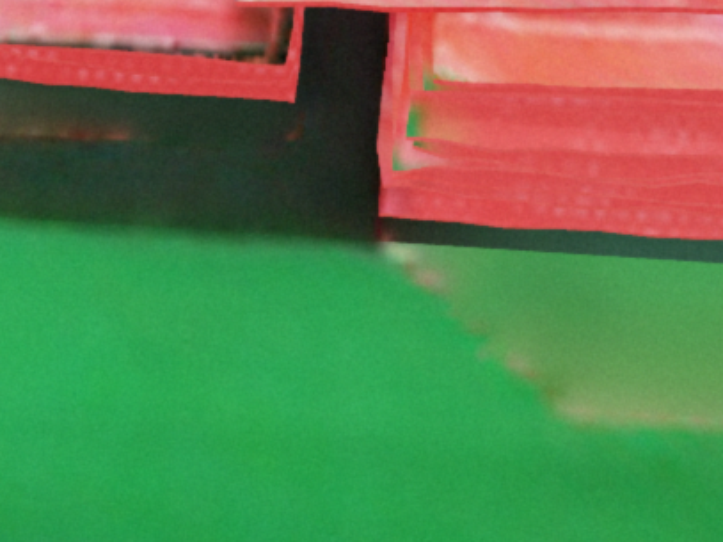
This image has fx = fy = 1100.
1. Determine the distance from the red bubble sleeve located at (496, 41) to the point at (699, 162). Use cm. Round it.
8
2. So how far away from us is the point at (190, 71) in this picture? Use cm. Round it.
40
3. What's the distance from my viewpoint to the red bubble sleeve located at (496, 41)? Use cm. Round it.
32
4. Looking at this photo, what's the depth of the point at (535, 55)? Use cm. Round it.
32
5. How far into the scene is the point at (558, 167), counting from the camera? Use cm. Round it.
35
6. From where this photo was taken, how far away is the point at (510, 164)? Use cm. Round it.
35
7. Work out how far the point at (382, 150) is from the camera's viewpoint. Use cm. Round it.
38
